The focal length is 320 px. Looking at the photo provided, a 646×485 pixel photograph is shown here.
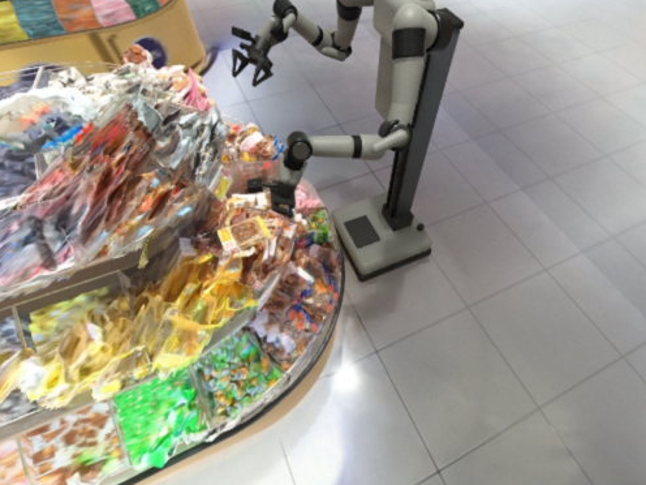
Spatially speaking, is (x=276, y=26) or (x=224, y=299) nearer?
(x=224, y=299)

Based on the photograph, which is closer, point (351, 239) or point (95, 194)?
point (95, 194)

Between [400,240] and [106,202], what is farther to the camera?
[400,240]

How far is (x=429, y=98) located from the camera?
3.982ft

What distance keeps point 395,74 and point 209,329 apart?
813 millimetres

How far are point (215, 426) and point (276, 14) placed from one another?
1.314 m

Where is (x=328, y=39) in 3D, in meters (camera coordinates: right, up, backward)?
(0.029, 0.766, -1.276)

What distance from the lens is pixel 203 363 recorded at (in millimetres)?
1021

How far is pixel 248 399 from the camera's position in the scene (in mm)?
996

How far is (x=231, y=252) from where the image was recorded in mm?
838

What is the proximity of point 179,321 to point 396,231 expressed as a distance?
53.24 inches

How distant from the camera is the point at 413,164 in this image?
1481 mm

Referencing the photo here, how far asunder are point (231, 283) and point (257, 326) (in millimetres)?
297

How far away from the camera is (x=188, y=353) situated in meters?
0.755

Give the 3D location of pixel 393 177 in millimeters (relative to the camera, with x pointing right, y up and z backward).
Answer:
(368, 328, -1627)

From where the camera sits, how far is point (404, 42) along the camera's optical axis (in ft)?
2.718

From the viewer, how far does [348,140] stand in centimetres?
90.7

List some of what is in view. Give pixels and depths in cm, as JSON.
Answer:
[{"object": "white bag", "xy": [48, 115], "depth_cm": 65.8}]
